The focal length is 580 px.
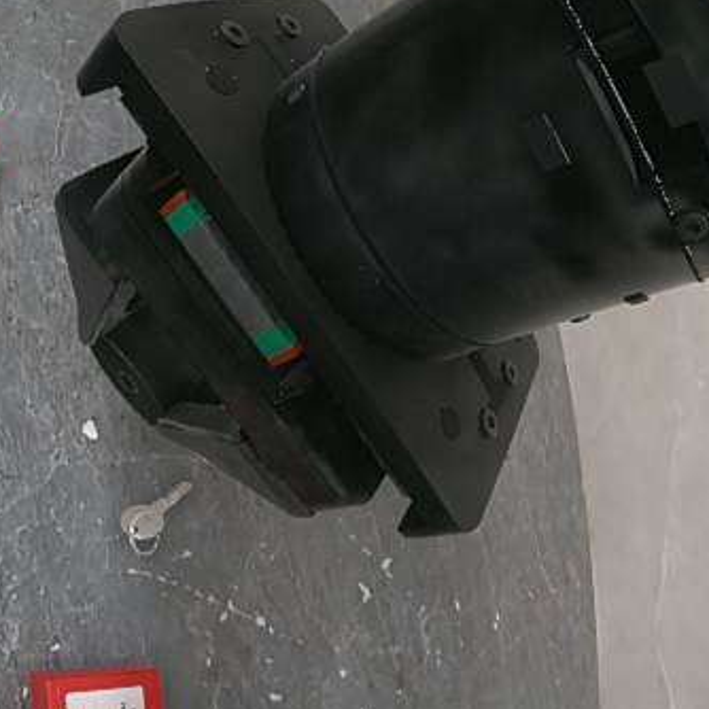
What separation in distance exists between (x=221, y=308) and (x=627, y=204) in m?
0.06

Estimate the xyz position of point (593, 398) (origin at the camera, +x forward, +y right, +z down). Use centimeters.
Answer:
(60.3, 26.1, 4.2)

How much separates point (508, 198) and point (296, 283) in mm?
31

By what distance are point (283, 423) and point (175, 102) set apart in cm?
5.3

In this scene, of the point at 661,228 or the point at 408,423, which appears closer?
the point at 661,228

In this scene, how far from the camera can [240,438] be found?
106 millimetres

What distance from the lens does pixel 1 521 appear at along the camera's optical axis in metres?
0.17

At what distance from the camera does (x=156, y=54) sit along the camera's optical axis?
74mm

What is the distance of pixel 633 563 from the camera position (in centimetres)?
52.5

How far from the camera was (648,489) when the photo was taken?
21.23 inches

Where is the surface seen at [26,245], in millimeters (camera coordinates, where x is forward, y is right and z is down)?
(214, -134, -49)

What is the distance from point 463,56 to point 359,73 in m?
0.02

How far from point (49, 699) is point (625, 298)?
0.626 ft

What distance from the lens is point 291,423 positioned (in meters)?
0.10

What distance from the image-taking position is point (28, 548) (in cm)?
17.8

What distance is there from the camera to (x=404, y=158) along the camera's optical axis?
0.07m

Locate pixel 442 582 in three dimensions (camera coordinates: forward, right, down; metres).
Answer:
(0.346, 0.056, 0.143)

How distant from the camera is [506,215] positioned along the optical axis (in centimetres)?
6.7

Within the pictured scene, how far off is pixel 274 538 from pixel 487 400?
18.1cm
